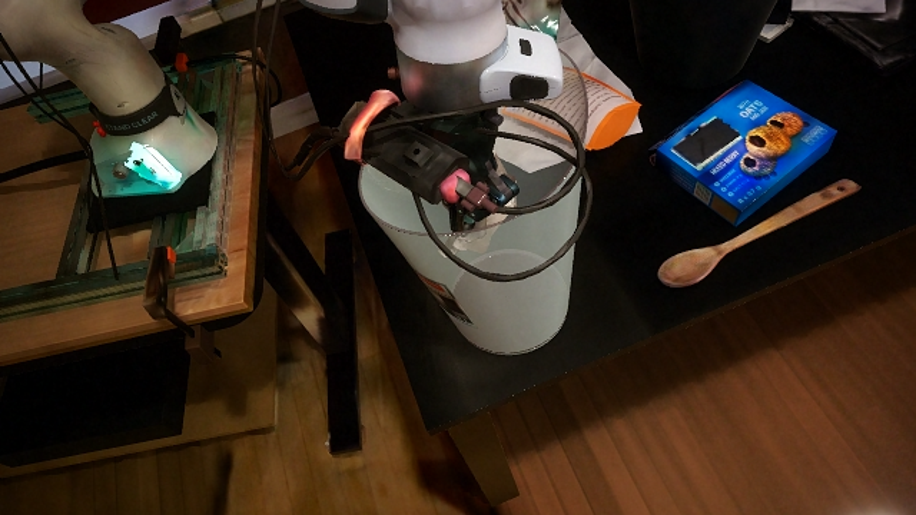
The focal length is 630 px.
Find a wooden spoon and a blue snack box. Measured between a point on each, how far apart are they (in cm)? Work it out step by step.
Wooden spoon: at (689, 266), depth ≈ 82.6 cm
Blue snack box: at (733, 180), depth ≈ 84.6 cm
Gap across the image ≈ 13.3 cm
Depth gap = 84.6 - 82.6 = 2.0 cm
Total distance = √(gap across the image² + depth gap²) = √(13.3² + 2.0²) = 13.4 cm
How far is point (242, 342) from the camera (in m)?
1.662
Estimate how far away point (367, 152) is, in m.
0.492
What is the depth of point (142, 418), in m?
1.488
